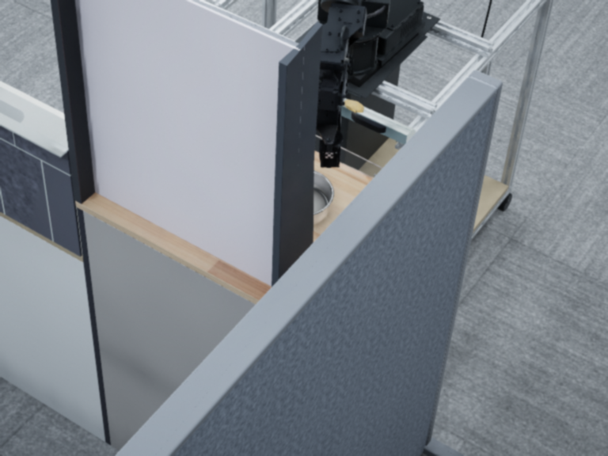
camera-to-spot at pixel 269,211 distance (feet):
5.2
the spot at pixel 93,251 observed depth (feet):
6.0
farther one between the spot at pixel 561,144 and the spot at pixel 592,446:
spot at pixel 561,144
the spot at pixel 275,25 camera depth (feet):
6.9
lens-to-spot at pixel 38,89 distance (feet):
9.4
